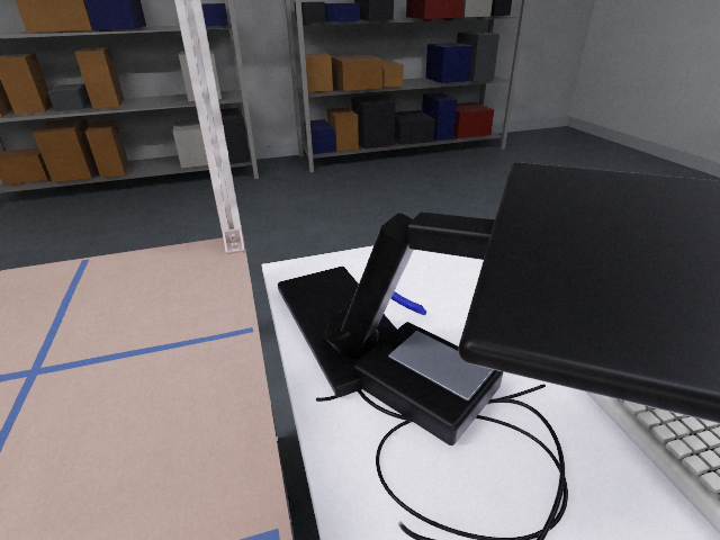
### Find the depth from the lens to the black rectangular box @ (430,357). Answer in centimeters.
55.3 cm

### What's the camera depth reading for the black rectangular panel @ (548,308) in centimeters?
28.3 cm

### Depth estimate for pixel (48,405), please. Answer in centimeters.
42.6 cm

